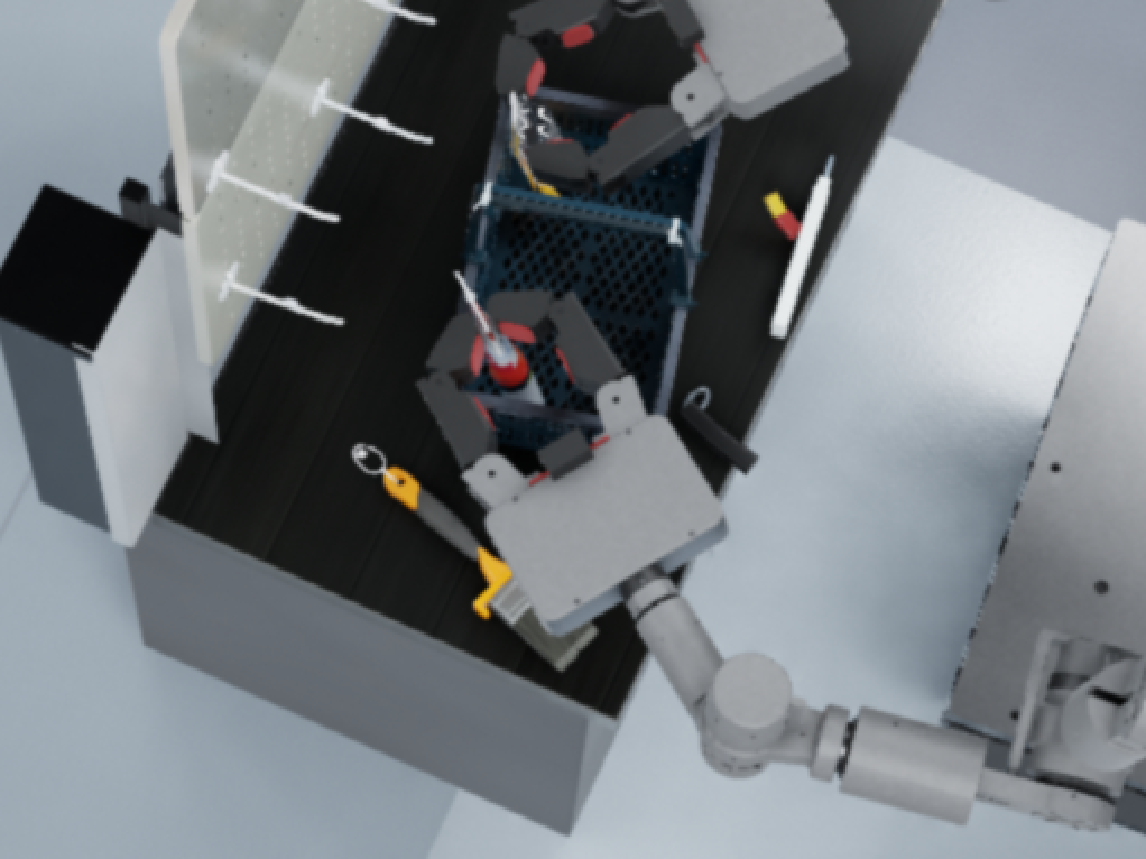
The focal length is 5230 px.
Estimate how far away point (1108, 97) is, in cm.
545.0
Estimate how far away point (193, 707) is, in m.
5.218
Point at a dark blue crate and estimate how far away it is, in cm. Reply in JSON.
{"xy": [485, 259], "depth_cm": 449.3}
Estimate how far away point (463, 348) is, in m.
4.413
